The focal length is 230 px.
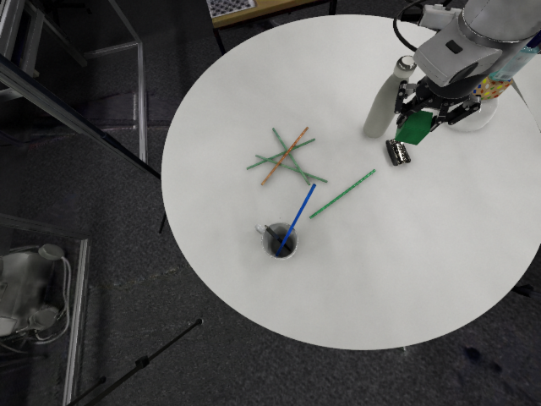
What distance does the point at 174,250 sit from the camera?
57.22 inches

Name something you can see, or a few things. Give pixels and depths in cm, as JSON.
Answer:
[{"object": "green block", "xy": [415, 123], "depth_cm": 46.2}]

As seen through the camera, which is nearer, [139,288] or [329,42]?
[329,42]

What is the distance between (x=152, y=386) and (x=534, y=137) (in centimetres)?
193.6

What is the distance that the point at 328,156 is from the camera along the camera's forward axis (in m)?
0.727

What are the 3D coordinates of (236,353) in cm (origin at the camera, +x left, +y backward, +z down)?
(18.6, -122.6, 82.1)

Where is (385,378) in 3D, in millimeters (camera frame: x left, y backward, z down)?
(-571, -1116, 868)

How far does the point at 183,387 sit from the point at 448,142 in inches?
64.19

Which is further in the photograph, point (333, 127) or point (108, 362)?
point (108, 362)

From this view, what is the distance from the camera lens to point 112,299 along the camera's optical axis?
1399 millimetres

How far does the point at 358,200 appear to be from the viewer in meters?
0.670

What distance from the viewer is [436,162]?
26.72 inches

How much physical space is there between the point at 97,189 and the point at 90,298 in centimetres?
75.7

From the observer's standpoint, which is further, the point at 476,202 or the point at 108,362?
the point at 108,362

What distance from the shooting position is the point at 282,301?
60.6cm

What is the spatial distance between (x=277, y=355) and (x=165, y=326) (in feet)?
2.193

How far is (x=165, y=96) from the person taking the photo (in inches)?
74.52

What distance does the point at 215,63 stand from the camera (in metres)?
0.920
